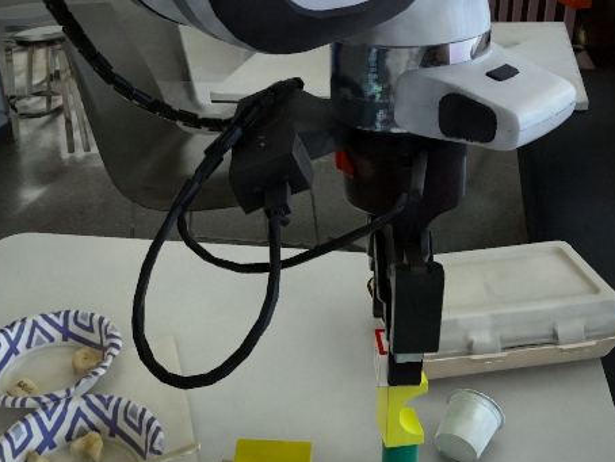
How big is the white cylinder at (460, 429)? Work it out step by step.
Actual size ≈ 6.2 cm
Opposite edges: (442, 453), (487, 395)
Size in the image = √((487 − 442)² + (453 − 395)²) = 73 px
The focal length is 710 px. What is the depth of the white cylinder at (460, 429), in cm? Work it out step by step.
Depth = focal length × actual size / size in the image = 710 × 6.2 / 73 = 60.3 cm
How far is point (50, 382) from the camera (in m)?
0.72
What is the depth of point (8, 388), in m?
0.72
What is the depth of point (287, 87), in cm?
43.8
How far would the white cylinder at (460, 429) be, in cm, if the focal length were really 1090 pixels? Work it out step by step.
Depth = focal length × actual size / size in the image = 1090 × 6.2 / 73 = 92.6 cm
